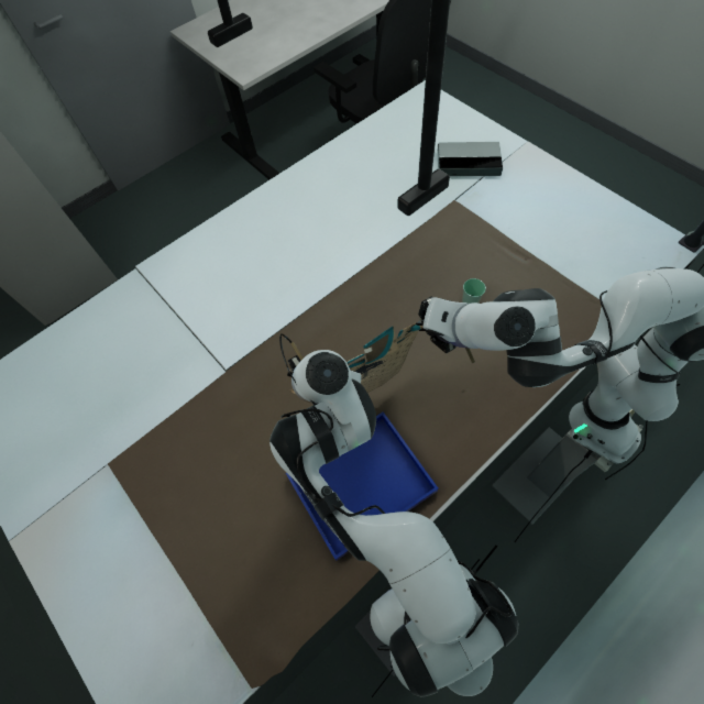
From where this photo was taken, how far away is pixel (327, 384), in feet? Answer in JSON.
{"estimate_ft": 2.6}
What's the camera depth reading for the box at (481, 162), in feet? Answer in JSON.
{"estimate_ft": 6.8}
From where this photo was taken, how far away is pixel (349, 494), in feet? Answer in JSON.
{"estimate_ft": 4.9}
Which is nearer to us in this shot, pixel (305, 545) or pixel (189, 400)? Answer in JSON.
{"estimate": "pixel (305, 545)"}
